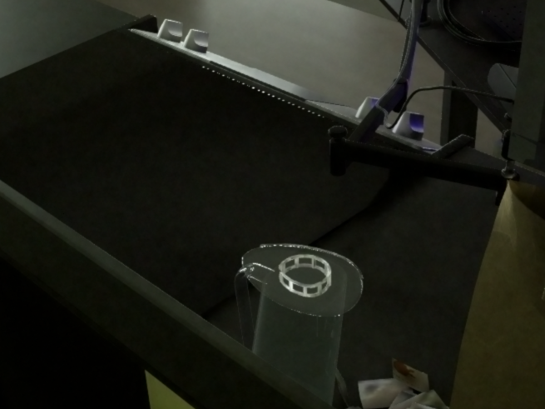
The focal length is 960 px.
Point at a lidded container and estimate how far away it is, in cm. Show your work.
Pixel: (293, 281)
Opposite edges: (242, 266), (361, 290)
Apparent size = sqrt((361 - 242)**2 + (290 - 266)**2) = 121 px
Real size ~ 12.5 cm
Distance = focal length * real size / apparent size = 960 * 12.5 / 121 = 99.2 cm
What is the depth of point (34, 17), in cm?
207.2
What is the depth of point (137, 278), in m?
1.13
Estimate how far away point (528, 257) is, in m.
0.81
